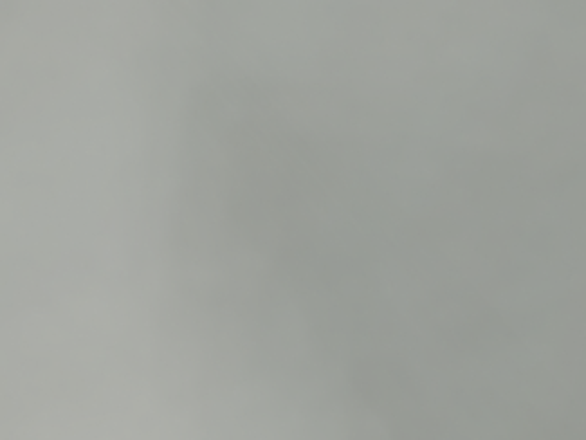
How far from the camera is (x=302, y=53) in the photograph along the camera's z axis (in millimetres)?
308

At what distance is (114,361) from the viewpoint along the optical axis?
0.282 m

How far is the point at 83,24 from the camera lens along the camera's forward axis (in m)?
0.313

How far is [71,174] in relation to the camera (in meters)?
0.299

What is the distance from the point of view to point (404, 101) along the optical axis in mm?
302

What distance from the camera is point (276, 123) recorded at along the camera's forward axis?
301 millimetres

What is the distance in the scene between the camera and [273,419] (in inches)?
10.85

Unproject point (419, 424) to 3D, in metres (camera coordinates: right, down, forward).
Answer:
(0.023, 0.037, 0.274)

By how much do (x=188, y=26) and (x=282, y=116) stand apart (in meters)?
0.029

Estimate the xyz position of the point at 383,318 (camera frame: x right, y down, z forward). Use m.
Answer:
(0.017, 0.019, 0.283)

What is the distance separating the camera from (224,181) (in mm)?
296

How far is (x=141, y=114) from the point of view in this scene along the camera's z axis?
304 mm

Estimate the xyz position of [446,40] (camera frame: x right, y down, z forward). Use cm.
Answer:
(3.1, -3.6, 30.7)
